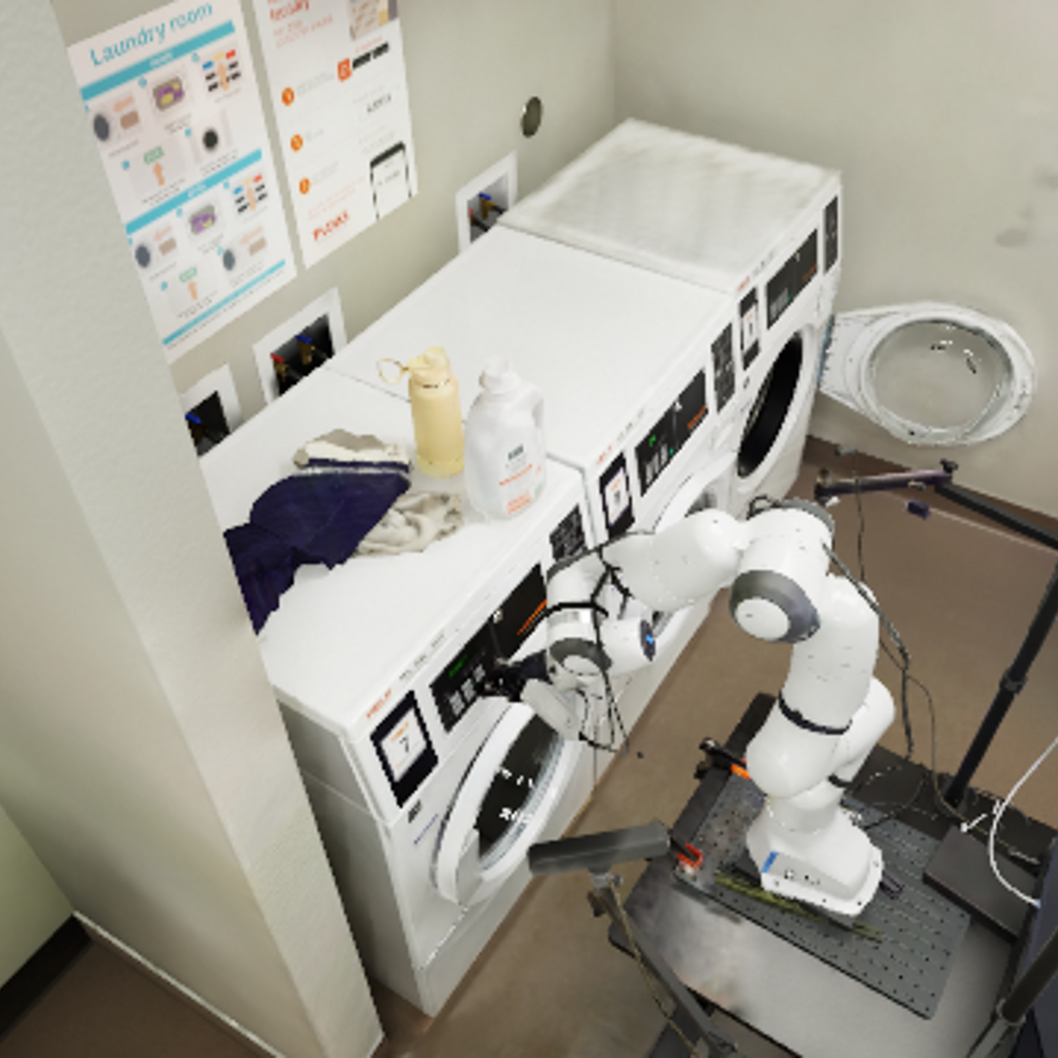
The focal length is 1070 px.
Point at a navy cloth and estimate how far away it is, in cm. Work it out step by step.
Location: (304, 533)
Endpoints: (268, 487), (349, 560)
Apparent size = √((349 - 268)² + (560 - 487)²) = 109 px
Real size ≈ 18.8 cm
Depth = focal length × real size / apparent size = 1070 × 18.8 / 109 = 184.6 cm
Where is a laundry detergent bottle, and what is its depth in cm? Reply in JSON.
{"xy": [512, 412], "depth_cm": 179.7}
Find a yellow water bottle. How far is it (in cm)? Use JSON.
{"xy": [433, 430], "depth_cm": 192.8}
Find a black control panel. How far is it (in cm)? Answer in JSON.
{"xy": [527, 618], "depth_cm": 197.6}
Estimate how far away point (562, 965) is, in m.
2.491
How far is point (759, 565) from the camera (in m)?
1.359
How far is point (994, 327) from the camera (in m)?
2.929
